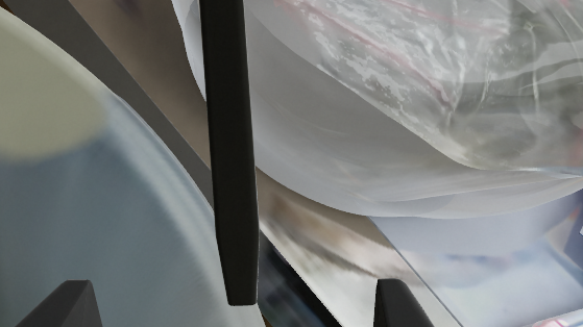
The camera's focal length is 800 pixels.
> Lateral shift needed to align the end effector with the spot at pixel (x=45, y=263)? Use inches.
Left by 4.1 inches.
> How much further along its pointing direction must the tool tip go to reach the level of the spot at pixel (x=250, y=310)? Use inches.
~4.7 inches.
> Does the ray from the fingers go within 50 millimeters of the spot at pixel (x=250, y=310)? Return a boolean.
False
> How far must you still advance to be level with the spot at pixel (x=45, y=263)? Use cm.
~17.7 centimeters.
